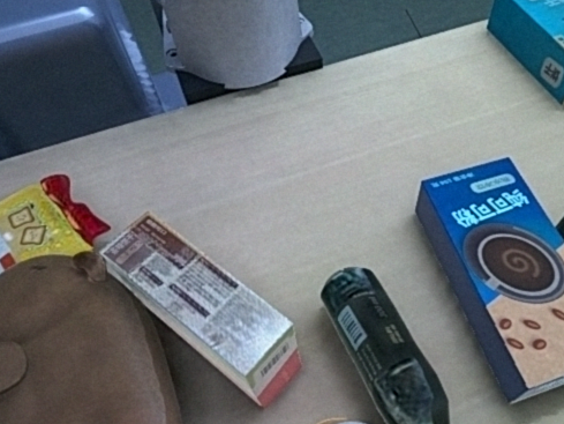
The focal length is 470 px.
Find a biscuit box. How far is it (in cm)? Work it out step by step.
Location: (187, 277)
Endpoints: (123, 231), (291, 377)
Size in the image = sqrt((291 - 123)^2 + (377 - 231)^2) = 223 px
Actual size ≈ 17.1 cm
Distance = focal length * actual size / size in the image = 470 * 17.1 / 223 = 36.0 cm
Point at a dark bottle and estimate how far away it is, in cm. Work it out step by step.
Location: (380, 326)
Endpoints: (361, 376), (416, 344)
Size in the image = sqrt((416 - 361)^2 + (376 - 344)^2) = 64 px
Actual size ≈ 4.9 cm
Distance = focal length * actual size / size in the image = 470 * 4.9 / 64 = 36.0 cm
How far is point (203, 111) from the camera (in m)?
0.551
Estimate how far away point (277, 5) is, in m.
0.520
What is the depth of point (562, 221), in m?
0.438
